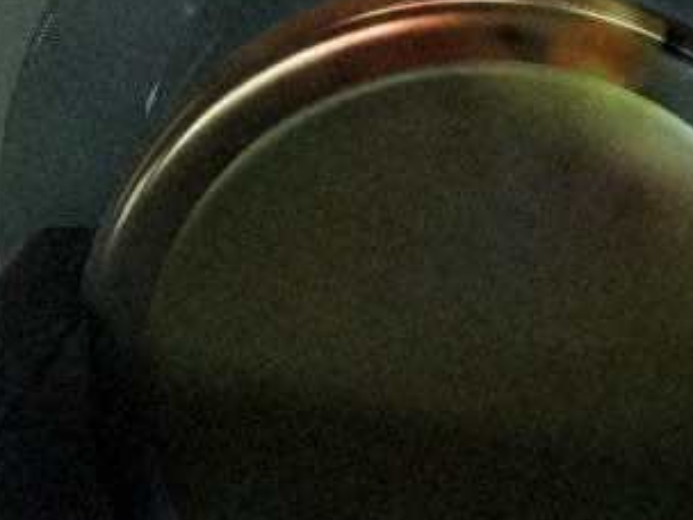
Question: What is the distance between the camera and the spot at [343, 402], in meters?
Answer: 0.096 m

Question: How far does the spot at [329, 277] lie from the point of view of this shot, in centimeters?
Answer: 9.4 cm

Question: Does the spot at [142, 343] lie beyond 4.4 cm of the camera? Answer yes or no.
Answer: Yes

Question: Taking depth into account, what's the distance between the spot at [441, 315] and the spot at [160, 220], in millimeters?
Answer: 16 mm

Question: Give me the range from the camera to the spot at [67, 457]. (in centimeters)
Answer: 9.2 cm

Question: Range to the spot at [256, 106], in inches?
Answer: 3.6 in

